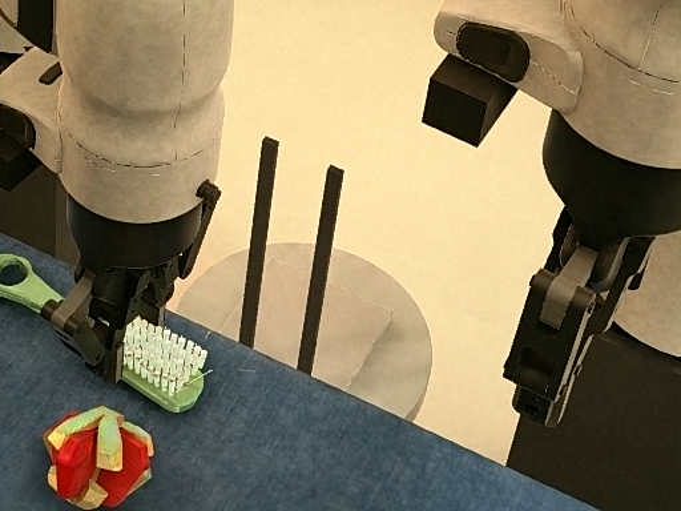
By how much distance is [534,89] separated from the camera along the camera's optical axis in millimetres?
858

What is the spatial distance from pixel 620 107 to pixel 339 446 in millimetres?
536

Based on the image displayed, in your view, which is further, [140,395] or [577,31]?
[140,395]

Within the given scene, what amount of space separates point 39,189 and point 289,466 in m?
0.36

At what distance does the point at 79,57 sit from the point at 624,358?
1.507 feet

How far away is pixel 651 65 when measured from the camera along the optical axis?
0.81m

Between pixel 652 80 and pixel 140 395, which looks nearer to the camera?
pixel 652 80

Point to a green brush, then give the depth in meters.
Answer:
(153, 359), 1.323 meters

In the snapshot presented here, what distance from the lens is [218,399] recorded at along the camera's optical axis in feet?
4.40

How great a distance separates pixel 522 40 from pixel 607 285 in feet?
0.41

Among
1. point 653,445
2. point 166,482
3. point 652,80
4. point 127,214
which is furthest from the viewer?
point 653,445

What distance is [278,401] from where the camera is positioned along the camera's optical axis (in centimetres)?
134.4

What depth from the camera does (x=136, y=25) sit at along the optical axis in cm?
107.6

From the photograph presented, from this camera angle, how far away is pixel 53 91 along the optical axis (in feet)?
3.92

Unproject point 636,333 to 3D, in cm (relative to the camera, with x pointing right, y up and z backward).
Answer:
(18.4, -4.8, -138.7)

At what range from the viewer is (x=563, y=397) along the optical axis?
37.31 inches

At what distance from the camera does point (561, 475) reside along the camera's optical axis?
151.9 cm

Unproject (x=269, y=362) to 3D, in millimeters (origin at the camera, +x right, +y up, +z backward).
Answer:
(-43, -65, -1362)
